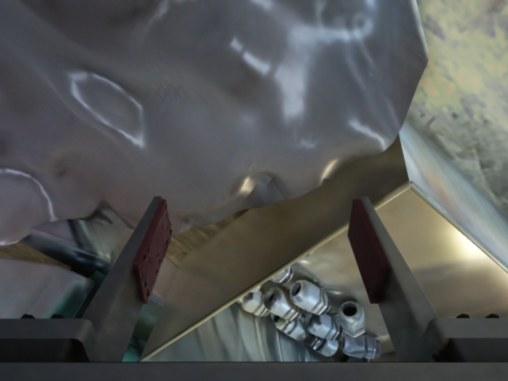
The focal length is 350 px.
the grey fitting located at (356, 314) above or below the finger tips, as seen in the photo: below
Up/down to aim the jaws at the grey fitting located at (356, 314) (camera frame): down
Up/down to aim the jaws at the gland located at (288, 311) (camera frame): down
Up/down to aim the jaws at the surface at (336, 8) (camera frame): up
